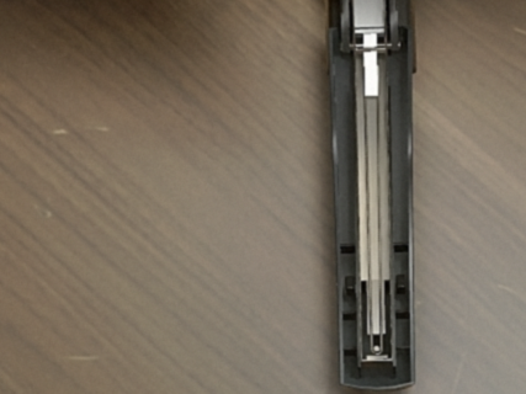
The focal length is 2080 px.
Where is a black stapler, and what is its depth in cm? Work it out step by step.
Location: (380, 100)
Edge pixels: (331, 135), (412, 132)
Size in pixels = sqrt((412 - 331)**2 + (135 - 132)**2) = 81 px
Actual size ~ 3.3 cm
Depth = focal length * actual size / size in pixels = 2080 * 3.3 / 81 = 84.7 cm
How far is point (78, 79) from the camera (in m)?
0.888
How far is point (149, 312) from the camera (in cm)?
85.3
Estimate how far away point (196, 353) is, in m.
0.846
